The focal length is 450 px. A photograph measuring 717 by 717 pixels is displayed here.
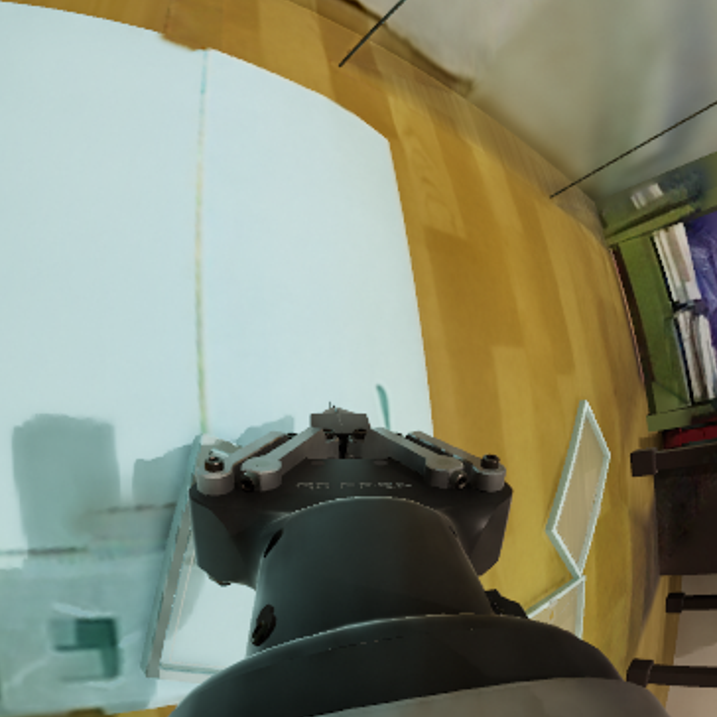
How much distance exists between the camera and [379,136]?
1.308ft

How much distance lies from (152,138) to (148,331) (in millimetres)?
131

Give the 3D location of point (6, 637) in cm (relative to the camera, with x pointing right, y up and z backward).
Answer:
(-16.2, -13.5, -13.5)

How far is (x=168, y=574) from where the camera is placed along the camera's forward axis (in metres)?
0.189

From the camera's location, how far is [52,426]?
17.8 cm

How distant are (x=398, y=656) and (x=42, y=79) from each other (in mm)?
330

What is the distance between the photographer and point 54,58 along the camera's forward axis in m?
0.201

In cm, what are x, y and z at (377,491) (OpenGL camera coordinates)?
(0.6, -3.7, -12.0)

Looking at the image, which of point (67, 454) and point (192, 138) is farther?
point (192, 138)

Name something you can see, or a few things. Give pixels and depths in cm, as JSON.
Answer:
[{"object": "clear framed panel", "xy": [582, 513], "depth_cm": 56.6}]

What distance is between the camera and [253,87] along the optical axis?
30.8 cm

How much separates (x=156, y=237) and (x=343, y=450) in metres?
0.166

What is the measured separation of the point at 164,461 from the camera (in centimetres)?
21.3

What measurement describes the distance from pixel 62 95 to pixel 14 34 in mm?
74

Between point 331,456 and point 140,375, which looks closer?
point 331,456

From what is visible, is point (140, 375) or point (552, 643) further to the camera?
point (140, 375)

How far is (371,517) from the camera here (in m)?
0.083

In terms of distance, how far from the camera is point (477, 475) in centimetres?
12.0
